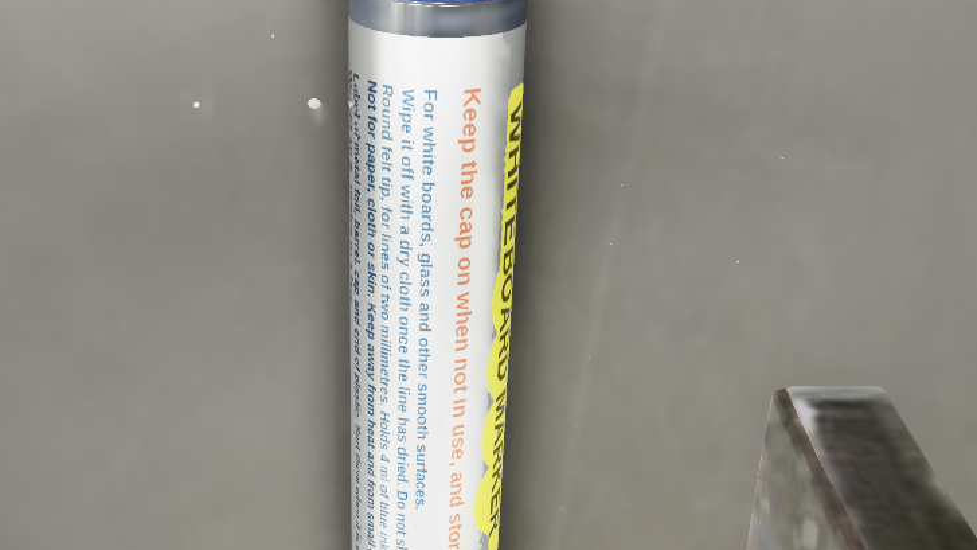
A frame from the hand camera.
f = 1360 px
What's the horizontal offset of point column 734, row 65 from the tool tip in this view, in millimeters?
Right by 38 mm

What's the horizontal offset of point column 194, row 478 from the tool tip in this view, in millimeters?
Left by 26 mm

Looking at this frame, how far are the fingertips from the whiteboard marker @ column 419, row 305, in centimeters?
5.2 cm

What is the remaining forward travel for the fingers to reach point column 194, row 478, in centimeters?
6.9 cm

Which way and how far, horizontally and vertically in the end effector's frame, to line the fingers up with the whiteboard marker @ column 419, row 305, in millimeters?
Right by 4 mm, down by 12 mm

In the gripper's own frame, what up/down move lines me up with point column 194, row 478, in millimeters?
Down by 45 mm

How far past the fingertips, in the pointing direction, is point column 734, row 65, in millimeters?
70 mm

